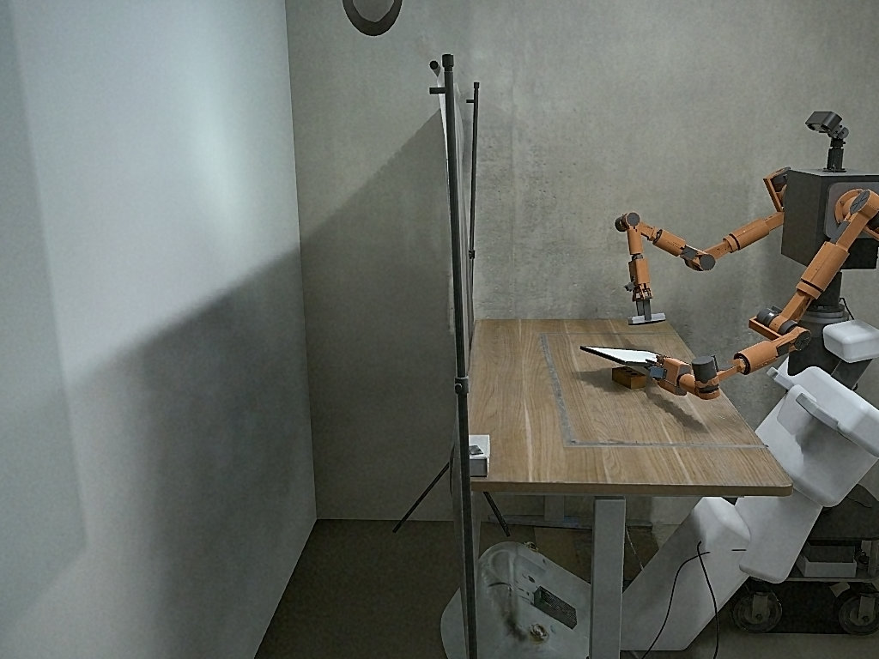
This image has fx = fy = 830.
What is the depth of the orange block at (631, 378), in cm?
255.7
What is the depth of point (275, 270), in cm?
288.0
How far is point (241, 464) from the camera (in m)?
2.503
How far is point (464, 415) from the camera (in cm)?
160.6
